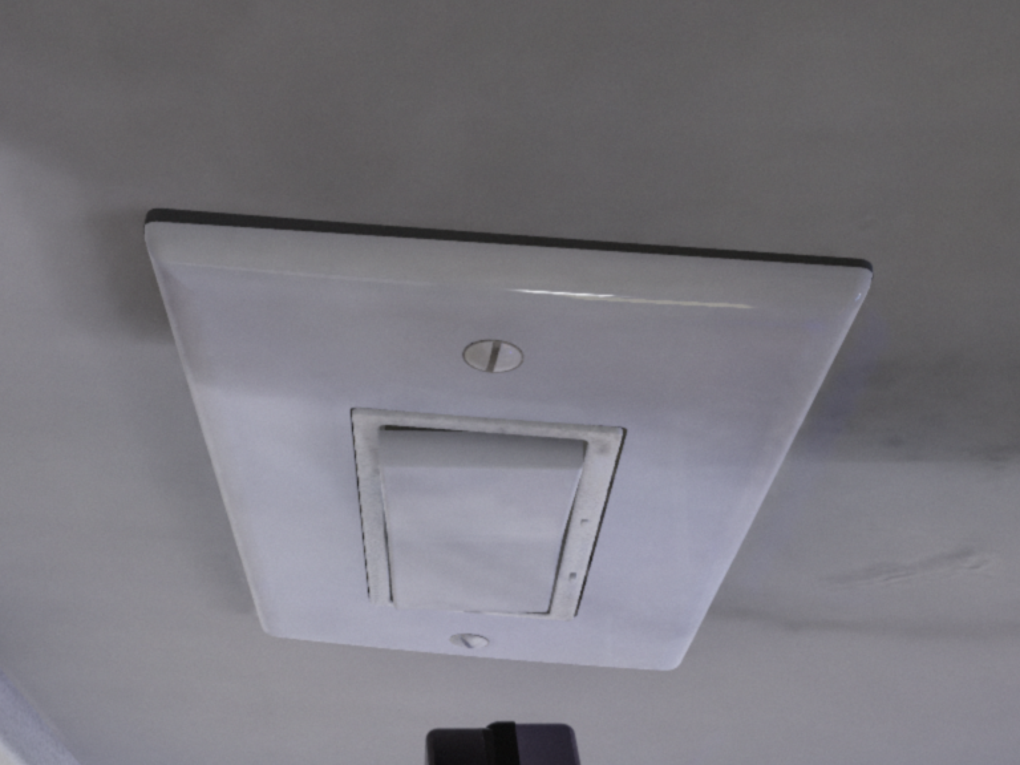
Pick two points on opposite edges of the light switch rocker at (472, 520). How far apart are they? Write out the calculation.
Real size ≈ 2.6 cm
Edges: (385, 519), (566, 523)
Size in pixels = √((566 − 385)² + (523 − 519)²) = 181 px
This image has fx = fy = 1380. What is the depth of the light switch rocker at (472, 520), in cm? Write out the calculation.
Distance from the camera = focal length × real size / size in pixels = 1380 × 2.6 / 181 = 19.8 cm
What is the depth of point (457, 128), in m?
0.136
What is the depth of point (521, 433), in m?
0.173
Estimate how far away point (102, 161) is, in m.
0.147
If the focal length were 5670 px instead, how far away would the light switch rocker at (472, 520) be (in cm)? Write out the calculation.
Distance from the camera = focal length × real size / size in pixels = 5670 × 2.6 / 181 = 81.4 cm
